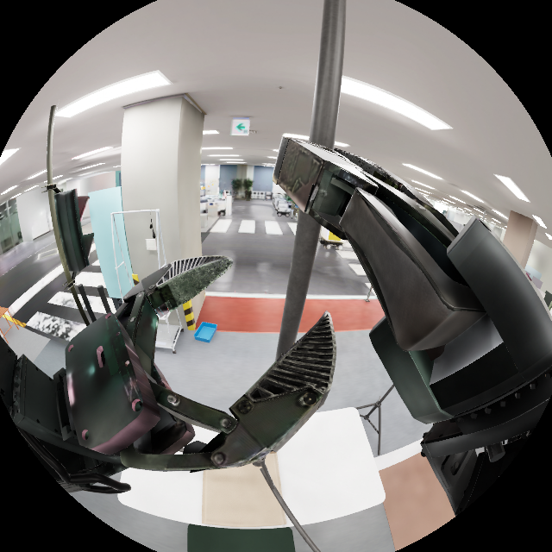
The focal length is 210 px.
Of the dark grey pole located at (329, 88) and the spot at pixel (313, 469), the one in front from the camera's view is the dark grey pole located at (329, 88).
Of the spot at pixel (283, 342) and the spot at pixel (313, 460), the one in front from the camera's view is the spot at pixel (283, 342).
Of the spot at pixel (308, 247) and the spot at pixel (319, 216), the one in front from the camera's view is the spot at pixel (319, 216).
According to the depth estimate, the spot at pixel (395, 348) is 55 millimeters from the camera.
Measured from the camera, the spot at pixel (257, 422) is 66 millimeters away.
